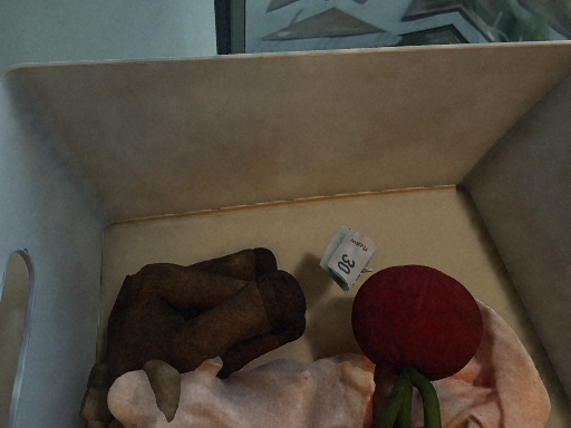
Operator: how far is the brown plush toy at (239,281) from pixel (329,360) in real life
A: 8.1 cm B: 16.9 cm C: 11.7 cm D: 24.5 cm
Robot: A
Operator: How far would I have to move to get from pixel (444,164) to pixel (504,80) in a straight line?
A: 9.2 cm B: 93.9 cm C: 19.9 cm D: 43.2 cm
Robot: A
Operator: From the camera, how far is pixel (206,344)?
A: 24.0 cm B: 15.1 cm
Robot: A
Operator: Does the brown plush toy at (239,281) fall at a range of less than 20 cm from the camera?
A: Yes B: No
Robot: B
